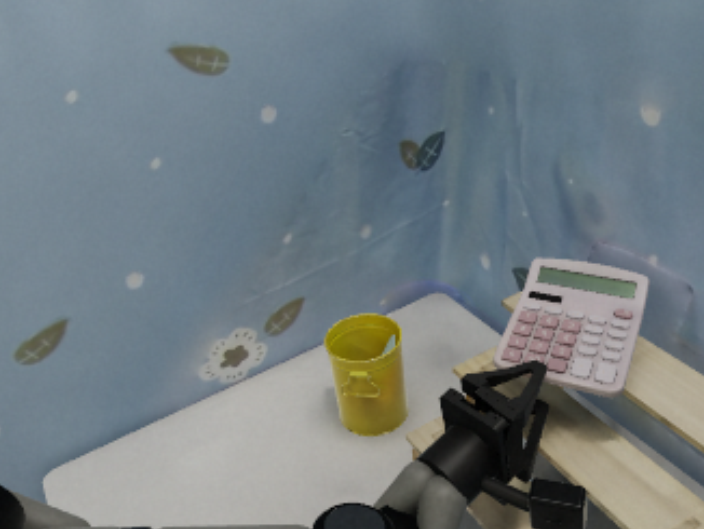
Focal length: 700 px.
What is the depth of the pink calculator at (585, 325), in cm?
67.7
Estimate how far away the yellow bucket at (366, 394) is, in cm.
85.0
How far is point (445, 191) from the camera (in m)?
1.01
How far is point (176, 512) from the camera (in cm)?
79.7
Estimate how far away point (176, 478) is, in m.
0.84
